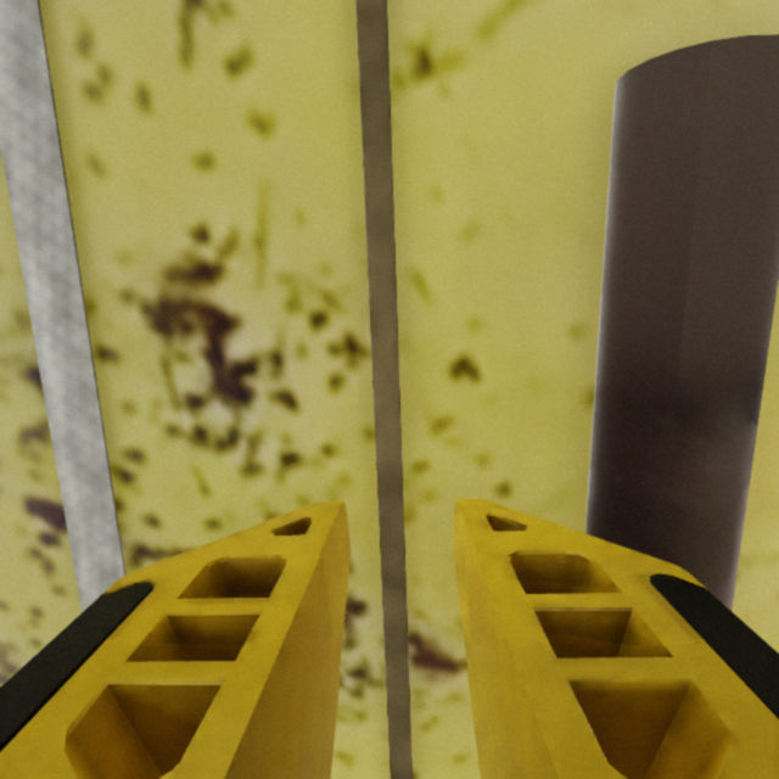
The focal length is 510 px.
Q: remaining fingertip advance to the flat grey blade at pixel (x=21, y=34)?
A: 5.7 cm in the pointing direction.
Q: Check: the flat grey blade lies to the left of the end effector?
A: Yes.
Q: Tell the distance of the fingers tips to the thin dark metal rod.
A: That's about 6.3 cm.
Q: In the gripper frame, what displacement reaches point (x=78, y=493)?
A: Move 7.9 cm to the left, 1.7 cm down and 2.4 cm forward.
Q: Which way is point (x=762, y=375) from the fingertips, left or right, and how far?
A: Probably 6.5 cm to the right.
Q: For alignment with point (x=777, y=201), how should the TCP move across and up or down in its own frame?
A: The in-plane displacement from the gripper axis to point (x=777, y=201) amounts to 6.1 cm to the right and 5.3 cm up.
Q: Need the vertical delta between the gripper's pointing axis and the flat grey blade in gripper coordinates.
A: 7.8 cm up in the wrist view.
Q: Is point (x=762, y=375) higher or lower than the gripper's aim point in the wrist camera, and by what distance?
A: Around 2.4 cm up, I think.
